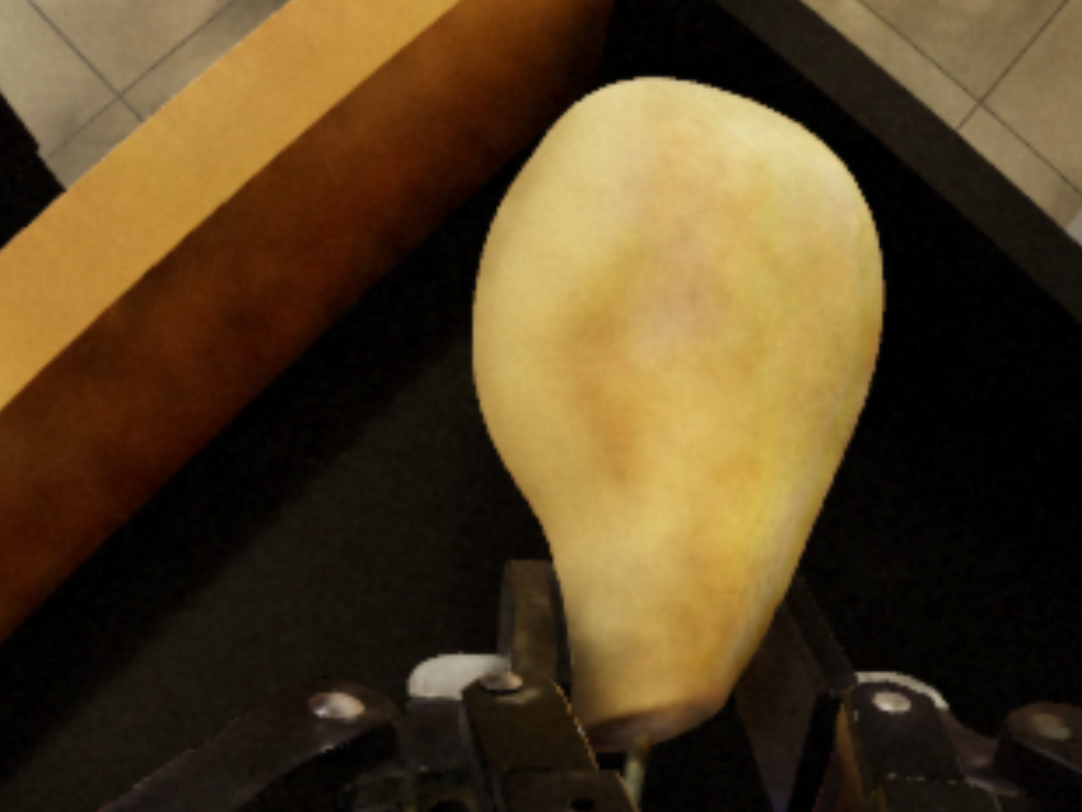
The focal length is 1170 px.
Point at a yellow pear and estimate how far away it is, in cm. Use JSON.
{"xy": [674, 449], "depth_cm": 14.8}
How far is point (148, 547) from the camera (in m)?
0.22
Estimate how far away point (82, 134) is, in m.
1.04
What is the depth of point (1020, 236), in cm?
19.0
